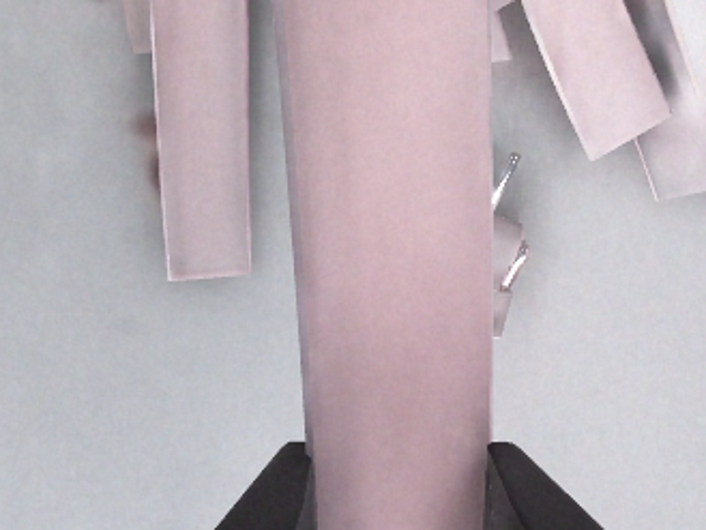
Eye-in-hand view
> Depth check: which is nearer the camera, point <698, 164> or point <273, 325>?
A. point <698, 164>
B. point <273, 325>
A
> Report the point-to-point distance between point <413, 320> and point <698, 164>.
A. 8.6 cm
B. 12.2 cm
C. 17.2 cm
B
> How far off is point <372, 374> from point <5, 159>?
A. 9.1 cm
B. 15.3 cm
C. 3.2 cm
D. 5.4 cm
B
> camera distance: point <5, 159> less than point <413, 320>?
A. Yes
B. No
B
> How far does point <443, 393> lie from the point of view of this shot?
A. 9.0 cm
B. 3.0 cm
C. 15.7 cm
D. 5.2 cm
A
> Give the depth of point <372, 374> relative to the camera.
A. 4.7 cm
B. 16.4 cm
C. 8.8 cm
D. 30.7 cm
C
